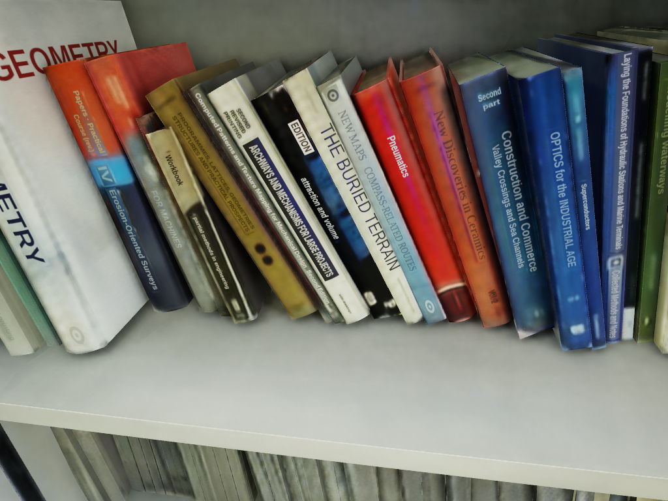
Query: What's the camera depth reading for the mustard brown book @ (235, 206) (centimeters)?
Result: 38.3 cm
Query: Give the depth of the ivory paperback @ (363, 206) relative to the camera. [centimeters]
Result: 36.9 cm
Query: What's the depth to the pale blue paperback @ (402, 248) (centimeters)?
Result: 38.6 cm
Query: How far into the scene is the blue book @ (520, 258), counting from the camera (centimeters)?
Result: 36.5 cm
Query: In this picture, how far from the camera is the point at (143, 87) (centimeters)?
Result: 37.9 cm
Query: What's the depth of the point at (625, 139) in this frame (centimeters)?
Result: 30.5 cm
Query: Camera distance of the point at (37, 154) (centimeters)?
Result: 34.8 cm
